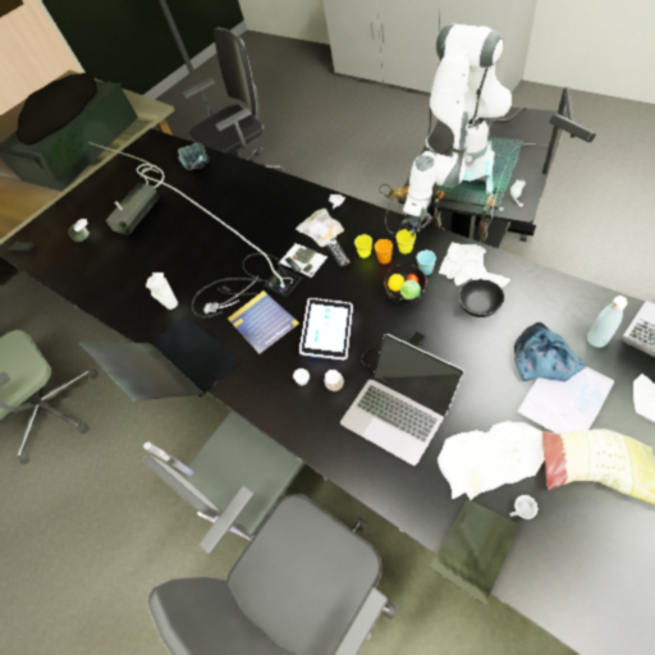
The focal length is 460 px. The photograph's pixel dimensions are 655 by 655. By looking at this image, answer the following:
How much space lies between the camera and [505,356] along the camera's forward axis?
5.656ft

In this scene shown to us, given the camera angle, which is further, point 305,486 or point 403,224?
point 305,486

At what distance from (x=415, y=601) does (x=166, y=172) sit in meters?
2.600

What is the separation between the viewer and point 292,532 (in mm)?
1767

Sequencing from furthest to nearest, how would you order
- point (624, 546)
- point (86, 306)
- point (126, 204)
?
point (126, 204) → point (86, 306) → point (624, 546)

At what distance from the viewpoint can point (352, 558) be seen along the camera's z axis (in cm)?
168.3

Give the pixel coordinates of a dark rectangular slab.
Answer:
(481, 566)

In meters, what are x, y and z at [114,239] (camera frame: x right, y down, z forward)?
(-1.150, -0.473, 2.487)

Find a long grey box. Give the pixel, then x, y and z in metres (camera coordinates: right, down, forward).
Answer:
(129, 216), at (-1.054, -0.590, 2.457)

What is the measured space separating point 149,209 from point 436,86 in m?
1.712

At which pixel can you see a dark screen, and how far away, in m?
(178, 360), 1.976 m

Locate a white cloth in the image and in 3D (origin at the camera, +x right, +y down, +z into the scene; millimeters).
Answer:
(459, 269), at (557, -245, 1938)

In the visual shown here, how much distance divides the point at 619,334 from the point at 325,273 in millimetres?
1188

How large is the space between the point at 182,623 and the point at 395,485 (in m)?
0.741

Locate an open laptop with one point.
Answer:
[392, 415]

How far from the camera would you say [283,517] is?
1804 mm

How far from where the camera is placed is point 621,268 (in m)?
2.682

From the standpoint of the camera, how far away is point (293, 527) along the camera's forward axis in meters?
1.776

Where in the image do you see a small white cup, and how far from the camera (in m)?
(528, 505), 1.435 m

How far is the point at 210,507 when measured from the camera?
1519 millimetres

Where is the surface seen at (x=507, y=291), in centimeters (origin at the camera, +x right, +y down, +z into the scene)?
(73.2, -14.8, 187.7)

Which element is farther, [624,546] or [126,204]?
[126,204]

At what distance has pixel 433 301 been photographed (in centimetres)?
191.3
